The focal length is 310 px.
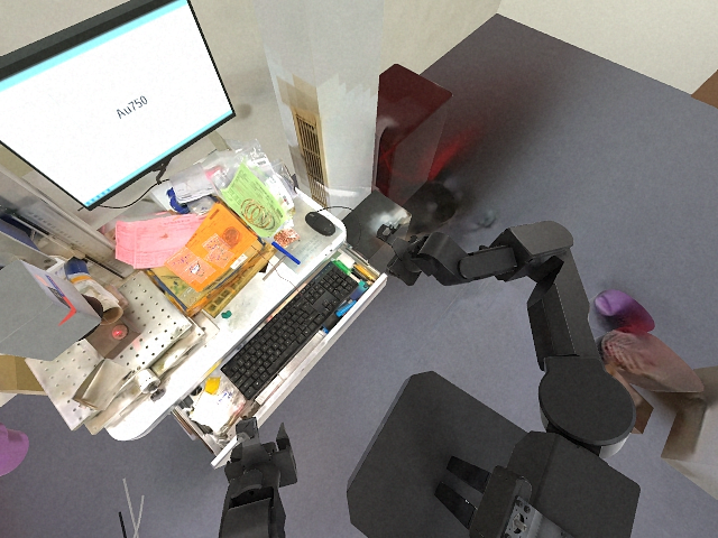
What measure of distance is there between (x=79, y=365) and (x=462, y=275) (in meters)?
0.861

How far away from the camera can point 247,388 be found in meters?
0.800

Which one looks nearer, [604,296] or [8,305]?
[8,305]

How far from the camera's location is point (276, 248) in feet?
2.992

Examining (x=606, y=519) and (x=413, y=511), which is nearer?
(x=606, y=519)

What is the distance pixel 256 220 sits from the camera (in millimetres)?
930

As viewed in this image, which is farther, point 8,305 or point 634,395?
point 634,395

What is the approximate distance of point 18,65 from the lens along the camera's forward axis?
1.638 ft

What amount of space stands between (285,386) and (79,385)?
1.461ft

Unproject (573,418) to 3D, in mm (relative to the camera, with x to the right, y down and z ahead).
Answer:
(319, 222, 453)

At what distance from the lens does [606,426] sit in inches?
17.02

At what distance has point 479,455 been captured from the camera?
3.740 feet

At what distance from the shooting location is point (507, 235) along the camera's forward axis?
2.126 ft

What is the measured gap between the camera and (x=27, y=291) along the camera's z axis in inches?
18.04

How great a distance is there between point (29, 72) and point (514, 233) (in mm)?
923

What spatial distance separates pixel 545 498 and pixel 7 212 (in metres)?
1.017

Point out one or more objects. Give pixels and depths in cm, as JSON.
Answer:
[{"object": "orange envelope", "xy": [237, 234], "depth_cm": 87.2}, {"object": "monitor", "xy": [143, 111], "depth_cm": 67.8}, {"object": "black keyboard", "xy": [254, 353], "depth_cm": 84.0}, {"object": "pink paper sheet", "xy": [173, 235], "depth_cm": 86.8}]

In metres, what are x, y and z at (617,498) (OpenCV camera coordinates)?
(0.340, 0.302, 0.402)
